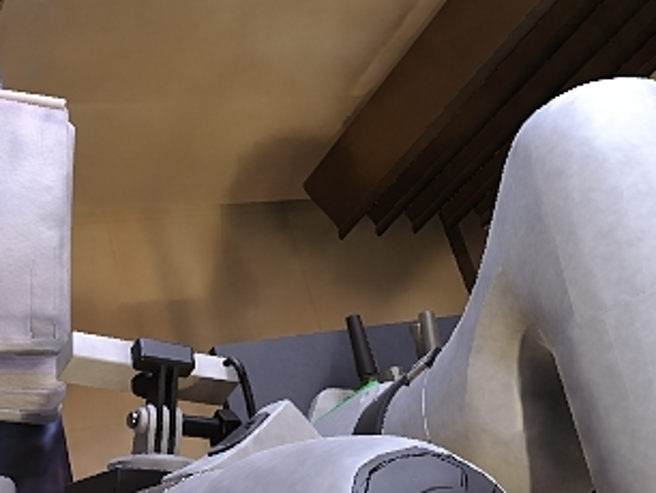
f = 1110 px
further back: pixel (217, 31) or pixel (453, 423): pixel (217, 31)
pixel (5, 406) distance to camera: 0.72 metres
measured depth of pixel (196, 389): 0.51 metres
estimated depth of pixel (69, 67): 1.28 metres
